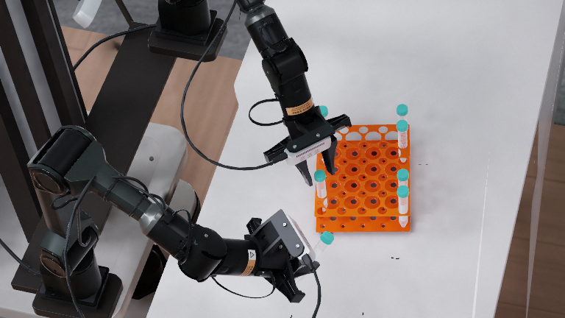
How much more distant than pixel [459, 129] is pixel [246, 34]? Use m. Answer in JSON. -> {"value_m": 1.19}
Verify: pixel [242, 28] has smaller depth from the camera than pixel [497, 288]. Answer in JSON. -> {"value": false}
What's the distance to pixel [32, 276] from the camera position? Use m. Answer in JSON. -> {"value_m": 2.72}
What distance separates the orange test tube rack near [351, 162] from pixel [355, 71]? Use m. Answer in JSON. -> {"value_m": 0.27}
